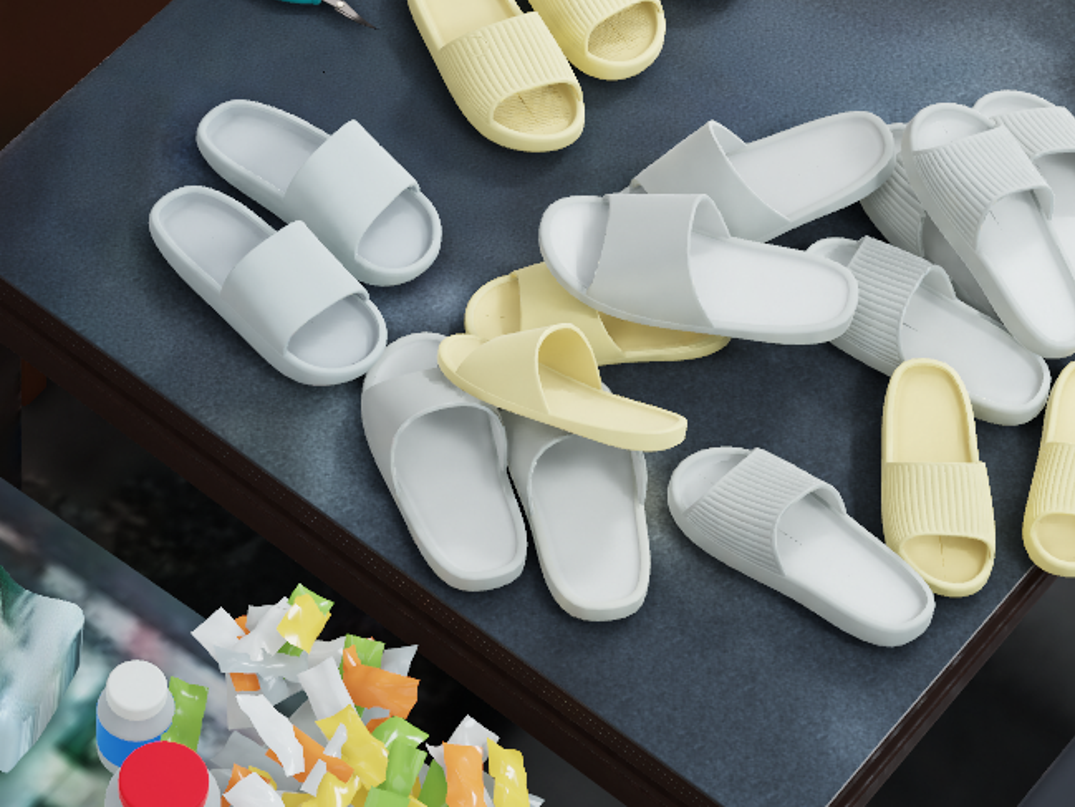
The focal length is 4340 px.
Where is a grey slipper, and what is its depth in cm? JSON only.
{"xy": [428, 474], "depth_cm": 373.3}
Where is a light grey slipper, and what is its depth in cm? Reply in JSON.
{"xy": [342, 183], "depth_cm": 382.8}
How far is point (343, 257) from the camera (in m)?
3.843
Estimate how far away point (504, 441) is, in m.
3.727
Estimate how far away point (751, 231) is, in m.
3.872
